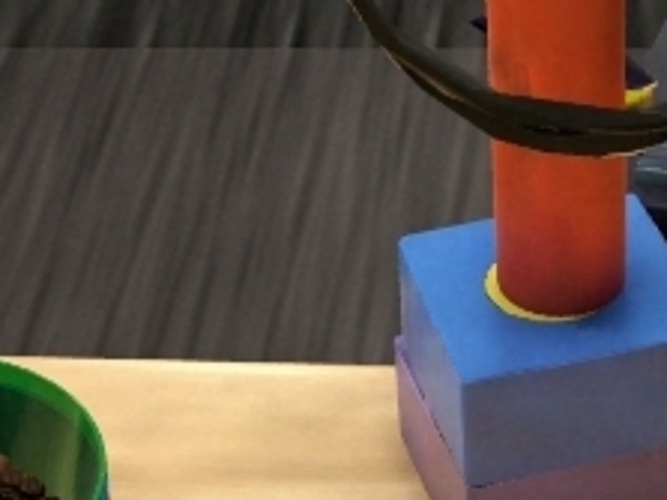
Looking at this photo, what's the depth of the spot at pixel <605, 324>? Round it. Write numbers in words. Answer: Seventy-four centimetres.
What depth would a depth sensor at the camera report for the spot at pixel <354, 447>? Round it. Write numbers in words. Answer: Eighty-two centimetres.
closest to cam between the blue block @ <474, 348> and the spot at pixel <219, 378>? Answer: The blue block @ <474, 348>.
Distance of the blue block @ <474, 348> relative to the spot at pixel <354, 447>? Round it. Write numbers in words. Answer: Ten centimetres.
